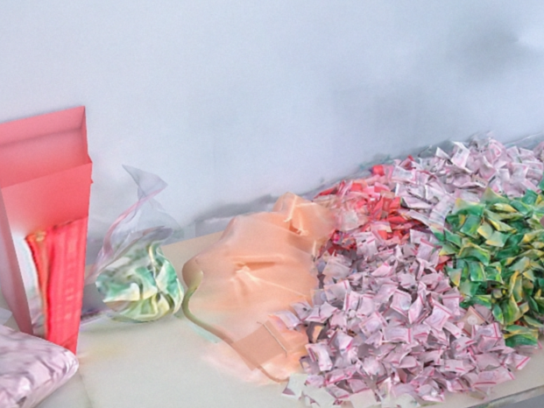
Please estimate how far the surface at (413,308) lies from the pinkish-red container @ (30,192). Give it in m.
0.81 metres

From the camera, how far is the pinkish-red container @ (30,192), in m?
2.42 metres

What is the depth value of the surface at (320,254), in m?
2.89 metres

